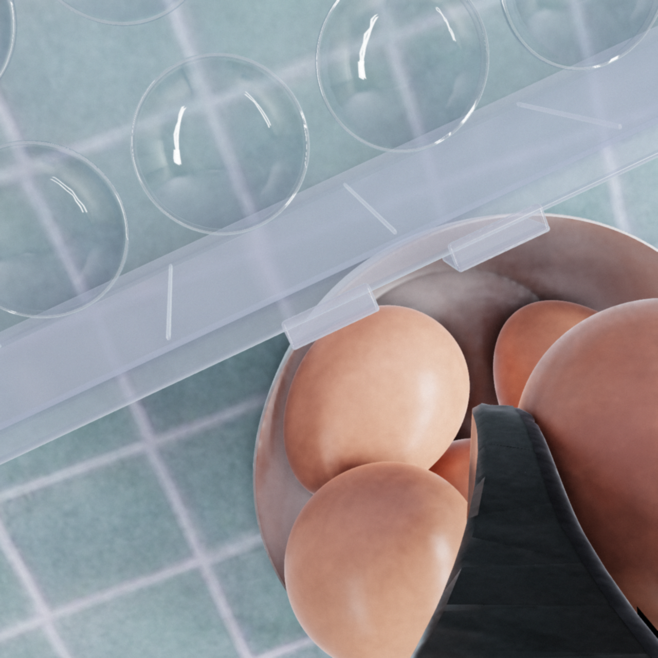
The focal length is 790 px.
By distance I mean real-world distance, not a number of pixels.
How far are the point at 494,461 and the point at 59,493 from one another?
15.8 cm

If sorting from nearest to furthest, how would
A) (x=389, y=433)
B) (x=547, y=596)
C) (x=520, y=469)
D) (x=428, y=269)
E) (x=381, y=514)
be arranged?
(x=547, y=596) < (x=520, y=469) < (x=381, y=514) < (x=389, y=433) < (x=428, y=269)

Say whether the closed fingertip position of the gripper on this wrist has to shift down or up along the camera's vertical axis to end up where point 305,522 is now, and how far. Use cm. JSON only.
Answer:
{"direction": "down", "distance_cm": 2.3}

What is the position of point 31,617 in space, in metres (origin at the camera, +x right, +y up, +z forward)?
(-0.085, -0.083, 0.227)

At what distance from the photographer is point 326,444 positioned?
18.4 centimetres

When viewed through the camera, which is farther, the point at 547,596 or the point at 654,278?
the point at 654,278

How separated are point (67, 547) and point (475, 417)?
0.155 m

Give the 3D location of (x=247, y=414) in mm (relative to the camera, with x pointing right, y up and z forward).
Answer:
(-23, -24, 219)

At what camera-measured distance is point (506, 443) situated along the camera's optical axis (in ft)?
0.322

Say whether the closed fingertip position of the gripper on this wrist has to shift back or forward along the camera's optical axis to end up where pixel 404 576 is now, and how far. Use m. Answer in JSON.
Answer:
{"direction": "forward", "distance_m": 0.032}

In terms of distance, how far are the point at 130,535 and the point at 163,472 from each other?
0.021 metres

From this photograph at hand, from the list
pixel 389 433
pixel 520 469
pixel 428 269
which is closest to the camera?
pixel 520 469

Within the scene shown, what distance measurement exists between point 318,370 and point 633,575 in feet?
0.331

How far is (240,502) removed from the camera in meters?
0.226

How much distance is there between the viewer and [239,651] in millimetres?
240

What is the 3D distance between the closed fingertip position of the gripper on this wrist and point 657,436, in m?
0.026

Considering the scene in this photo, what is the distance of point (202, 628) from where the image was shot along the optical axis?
0.774 feet

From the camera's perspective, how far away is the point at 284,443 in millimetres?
206

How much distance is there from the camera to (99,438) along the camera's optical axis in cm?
21.5

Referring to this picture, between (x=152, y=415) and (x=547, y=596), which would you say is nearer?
(x=547, y=596)

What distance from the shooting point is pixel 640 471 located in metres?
0.094

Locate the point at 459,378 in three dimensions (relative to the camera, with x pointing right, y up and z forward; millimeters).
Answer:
(31, -12, 188)

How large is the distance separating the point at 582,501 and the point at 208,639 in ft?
0.556

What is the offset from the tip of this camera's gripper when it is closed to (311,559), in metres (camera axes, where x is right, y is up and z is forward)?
(-0.053, -0.029, 0.042)

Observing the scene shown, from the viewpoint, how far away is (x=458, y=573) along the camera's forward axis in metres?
0.072

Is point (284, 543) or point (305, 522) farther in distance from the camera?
point (284, 543)
